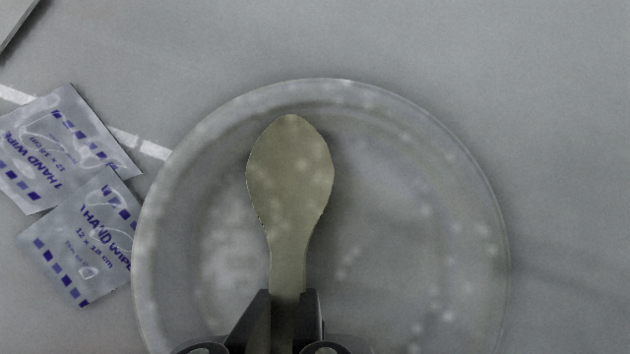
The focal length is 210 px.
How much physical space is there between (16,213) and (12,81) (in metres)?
0.065

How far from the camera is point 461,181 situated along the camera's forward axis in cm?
8.5

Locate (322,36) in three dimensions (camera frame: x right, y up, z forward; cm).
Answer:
(0.4, 6.9, 10.4)

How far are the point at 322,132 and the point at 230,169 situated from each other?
0.150 ft

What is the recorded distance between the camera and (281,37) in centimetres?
10.4

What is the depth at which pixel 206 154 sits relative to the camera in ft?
0.287

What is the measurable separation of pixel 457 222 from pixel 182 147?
11.8 cm

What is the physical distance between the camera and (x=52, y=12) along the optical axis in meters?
0.106

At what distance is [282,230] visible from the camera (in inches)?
3.26

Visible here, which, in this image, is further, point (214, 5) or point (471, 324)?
point (214, 5)

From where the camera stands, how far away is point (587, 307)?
3.87 inches

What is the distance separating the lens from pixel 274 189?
3.46 inches

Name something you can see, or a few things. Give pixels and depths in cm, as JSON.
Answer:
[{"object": "purple printed packet", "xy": [90, 240], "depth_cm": 9.6}, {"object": "cream spoon", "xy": [284, 147], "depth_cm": 9.0}, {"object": "hand wipe packet", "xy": [74, 146], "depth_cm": 10.0}]

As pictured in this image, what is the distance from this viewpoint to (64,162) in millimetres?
100

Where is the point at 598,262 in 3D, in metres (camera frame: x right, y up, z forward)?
(0.131, -0.040, 0.099)

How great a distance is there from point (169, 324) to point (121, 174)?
70 mm
